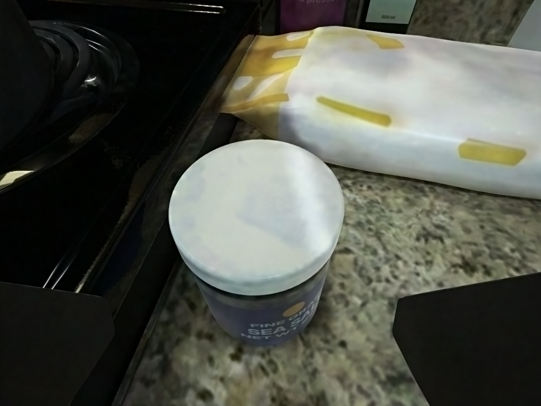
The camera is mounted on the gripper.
From where the picture was taken, pixel (310, 97) is about 7.8in away.
As the crow flies, the white plastic package at (443, 127) to pixel (310, 97) is 3.3in.
In camera coordinates, pixel (138, 34) has a depth of 10.3in.
distance from pixel (443, 151) to pixel (318, 203) is roughly 4.8in
The estimated depth of the white plastic package at (443, 127) from the camera is 7.2in.
Comparing pixel (416, 264) with pixel (152, 177), the object at greater depth is pixel (416, 264).
